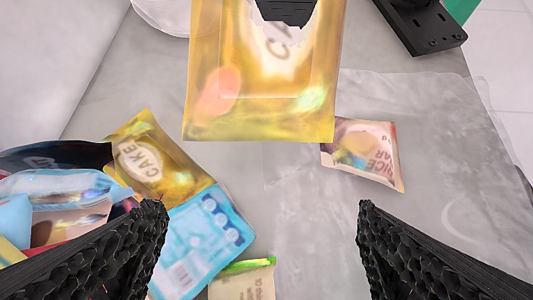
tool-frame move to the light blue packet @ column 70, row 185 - Left: 13 centimetres, down: 3 centimetres, forward: 5 centimetres.
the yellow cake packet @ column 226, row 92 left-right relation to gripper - Left.
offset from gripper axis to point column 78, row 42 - Left: 21 centimetres, up: 6 centimetres.
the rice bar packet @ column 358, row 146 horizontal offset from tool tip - Right: 9 centimetres.
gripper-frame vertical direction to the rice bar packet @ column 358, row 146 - Down.
